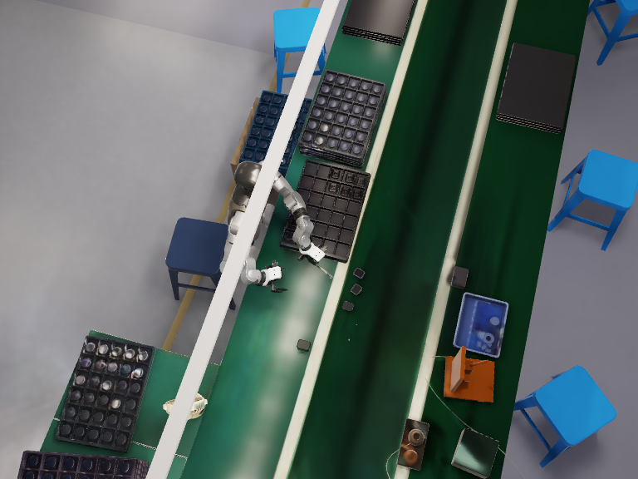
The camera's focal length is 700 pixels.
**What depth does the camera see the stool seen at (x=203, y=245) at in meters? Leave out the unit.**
3.53

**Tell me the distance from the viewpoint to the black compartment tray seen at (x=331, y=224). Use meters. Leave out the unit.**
3.21

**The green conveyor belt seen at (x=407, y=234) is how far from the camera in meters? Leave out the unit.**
3.20

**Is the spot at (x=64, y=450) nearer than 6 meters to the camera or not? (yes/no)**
Yes.

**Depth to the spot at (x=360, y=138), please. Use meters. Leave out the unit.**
3.30

